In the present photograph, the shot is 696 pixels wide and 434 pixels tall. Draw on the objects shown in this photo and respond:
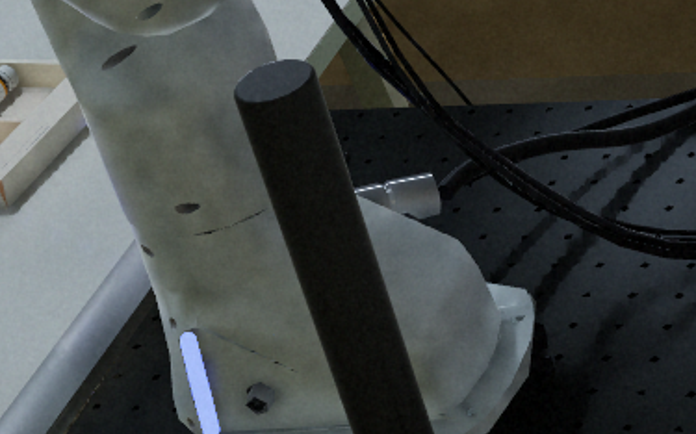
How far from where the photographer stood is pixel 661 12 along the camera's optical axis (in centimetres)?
313.6

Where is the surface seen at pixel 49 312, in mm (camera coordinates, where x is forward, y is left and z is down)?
(1530, 217, 70)

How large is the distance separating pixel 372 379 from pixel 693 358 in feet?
1.59

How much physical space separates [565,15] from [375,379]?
2.47 m

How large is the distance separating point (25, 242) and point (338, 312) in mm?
892

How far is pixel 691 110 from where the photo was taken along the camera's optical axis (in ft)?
4.67

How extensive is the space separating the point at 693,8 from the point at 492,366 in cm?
201.5

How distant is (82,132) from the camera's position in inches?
68.78

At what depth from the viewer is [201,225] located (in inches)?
44.81

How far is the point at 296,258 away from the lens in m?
0.76

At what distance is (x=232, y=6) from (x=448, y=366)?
9.05 inches

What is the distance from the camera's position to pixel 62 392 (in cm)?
145.3

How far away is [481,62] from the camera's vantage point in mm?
3159

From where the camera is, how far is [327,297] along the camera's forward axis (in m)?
0.76

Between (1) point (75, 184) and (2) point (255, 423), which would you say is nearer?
(2) point (255, 423)

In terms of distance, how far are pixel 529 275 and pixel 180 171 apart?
0.31 m

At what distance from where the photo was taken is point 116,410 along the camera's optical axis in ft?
4.41

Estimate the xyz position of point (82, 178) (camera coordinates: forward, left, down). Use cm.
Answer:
(168.2, 21.2, -3.0)

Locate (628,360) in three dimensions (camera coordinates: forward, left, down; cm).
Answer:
(124.2, -16.5, 8.5)
